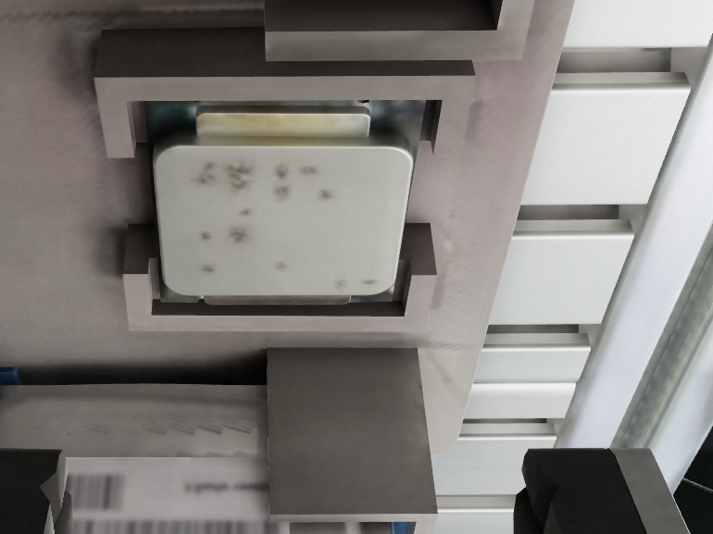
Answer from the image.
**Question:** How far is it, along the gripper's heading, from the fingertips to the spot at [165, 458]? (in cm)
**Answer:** approx. 6.2 centimetres

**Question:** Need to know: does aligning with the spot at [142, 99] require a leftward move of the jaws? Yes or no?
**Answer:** yes

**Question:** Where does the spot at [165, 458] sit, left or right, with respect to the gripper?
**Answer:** left

